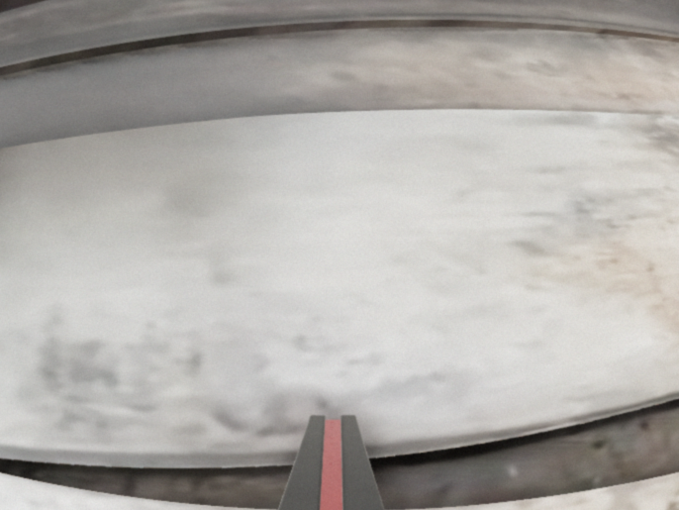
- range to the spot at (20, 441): 14.9 centimeters
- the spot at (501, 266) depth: 17.9 centimeters
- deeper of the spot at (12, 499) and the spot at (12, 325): the spot at (12, 325)
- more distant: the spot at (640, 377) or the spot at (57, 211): the spot at (57, 211)
